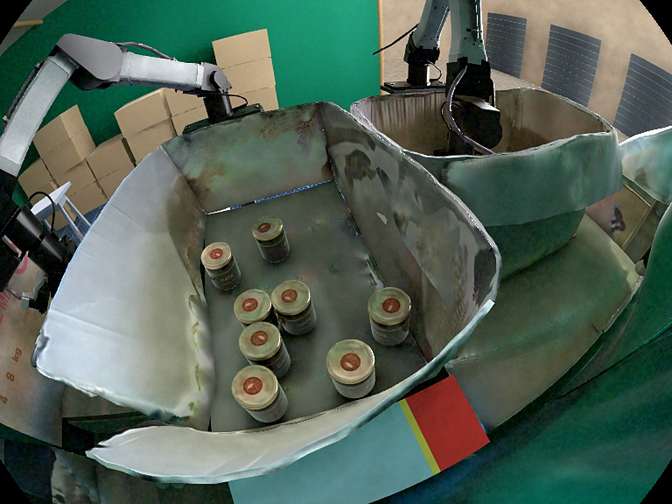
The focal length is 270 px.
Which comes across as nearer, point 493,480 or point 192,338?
point 493,480

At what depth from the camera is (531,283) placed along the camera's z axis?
42.0cm

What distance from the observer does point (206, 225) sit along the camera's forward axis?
49.4cm

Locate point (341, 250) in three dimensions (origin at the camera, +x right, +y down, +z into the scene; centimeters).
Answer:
(0.9, -0.2, 44.6)

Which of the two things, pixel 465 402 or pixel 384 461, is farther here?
pixel 465 402

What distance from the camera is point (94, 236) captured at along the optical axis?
0.776ft

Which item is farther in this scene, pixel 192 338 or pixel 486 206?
pixel 192 338

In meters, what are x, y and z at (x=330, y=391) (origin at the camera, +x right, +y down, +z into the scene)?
(-0.007, 0.165, 0.293)

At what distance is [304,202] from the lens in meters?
0.523

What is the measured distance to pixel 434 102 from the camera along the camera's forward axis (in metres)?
0.491

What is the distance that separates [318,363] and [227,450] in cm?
18.2

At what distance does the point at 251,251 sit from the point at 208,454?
1.176ft

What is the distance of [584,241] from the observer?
0.445 metres

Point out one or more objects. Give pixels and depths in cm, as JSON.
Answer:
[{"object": "jar", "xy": [345, 356], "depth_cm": 25.9}]

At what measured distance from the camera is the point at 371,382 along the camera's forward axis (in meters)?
0.268

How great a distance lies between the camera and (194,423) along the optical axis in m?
0.236

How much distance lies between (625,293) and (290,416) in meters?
0.694

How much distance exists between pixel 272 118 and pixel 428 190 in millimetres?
329
